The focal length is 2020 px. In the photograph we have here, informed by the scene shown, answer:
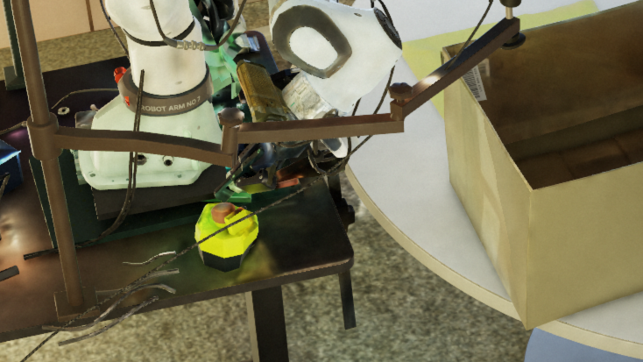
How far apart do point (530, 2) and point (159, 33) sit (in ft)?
3.266

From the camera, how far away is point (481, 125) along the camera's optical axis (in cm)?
290.4

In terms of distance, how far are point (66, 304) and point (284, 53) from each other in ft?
1.598

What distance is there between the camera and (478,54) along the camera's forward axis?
8.791 ft

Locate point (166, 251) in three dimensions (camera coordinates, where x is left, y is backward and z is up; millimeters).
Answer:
(228, -2962, -103)

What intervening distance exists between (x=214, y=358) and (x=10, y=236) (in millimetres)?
987

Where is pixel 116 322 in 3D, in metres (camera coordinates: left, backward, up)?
(0.286, -2.818, -0.197)

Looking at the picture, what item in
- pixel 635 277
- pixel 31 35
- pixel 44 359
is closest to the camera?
pixel 31 35

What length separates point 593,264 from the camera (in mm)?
2880

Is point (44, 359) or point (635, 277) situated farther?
point (44, 359)

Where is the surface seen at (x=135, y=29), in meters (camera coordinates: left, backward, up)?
(0.258, -2.798, 0.210)

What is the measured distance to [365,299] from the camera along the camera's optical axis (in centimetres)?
402.7

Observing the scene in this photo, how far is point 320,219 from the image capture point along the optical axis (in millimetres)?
2998

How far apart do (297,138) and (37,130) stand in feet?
1.131

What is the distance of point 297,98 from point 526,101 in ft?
1.467

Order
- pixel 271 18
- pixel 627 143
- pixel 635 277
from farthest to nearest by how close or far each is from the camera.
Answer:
1. pixel 627 143
2. pixel 635 277
3. pixel 271 18

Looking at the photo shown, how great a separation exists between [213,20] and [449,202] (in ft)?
1.527

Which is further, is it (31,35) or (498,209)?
(498,209)

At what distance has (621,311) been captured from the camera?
2928 millimetres

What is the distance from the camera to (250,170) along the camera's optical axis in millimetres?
2845

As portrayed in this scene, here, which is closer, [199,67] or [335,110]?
[335,110]

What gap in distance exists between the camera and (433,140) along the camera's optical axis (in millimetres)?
3258

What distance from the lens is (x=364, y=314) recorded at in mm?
3995
